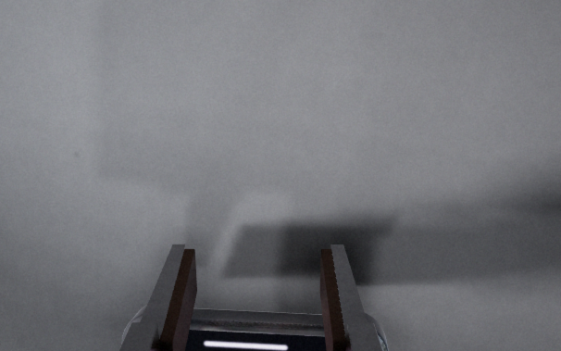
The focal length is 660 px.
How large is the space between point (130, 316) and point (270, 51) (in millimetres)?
95

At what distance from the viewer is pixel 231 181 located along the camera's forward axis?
20.4 centimetres

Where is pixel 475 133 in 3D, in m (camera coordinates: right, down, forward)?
(0.057, -0.012, 0.196)

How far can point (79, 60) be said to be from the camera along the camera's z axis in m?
0.202

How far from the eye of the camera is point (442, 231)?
201 millimetres

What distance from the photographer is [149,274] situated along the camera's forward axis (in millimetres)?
211

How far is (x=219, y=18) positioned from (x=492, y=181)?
9.4cm

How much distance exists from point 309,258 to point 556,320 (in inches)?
3.05

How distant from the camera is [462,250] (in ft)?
0.661

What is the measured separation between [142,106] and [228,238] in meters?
0.048

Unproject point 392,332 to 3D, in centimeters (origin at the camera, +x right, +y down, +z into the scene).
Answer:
(3.5, 4.9, 20.7)

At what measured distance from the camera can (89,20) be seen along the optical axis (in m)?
0.200

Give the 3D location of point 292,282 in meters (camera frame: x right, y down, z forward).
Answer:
(0.004, 0.033, 0.207)

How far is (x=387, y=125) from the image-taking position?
19.8 cm

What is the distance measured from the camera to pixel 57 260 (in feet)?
0.698

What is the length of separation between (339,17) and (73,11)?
0.262ft

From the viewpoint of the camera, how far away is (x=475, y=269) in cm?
20.2

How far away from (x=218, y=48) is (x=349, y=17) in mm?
40
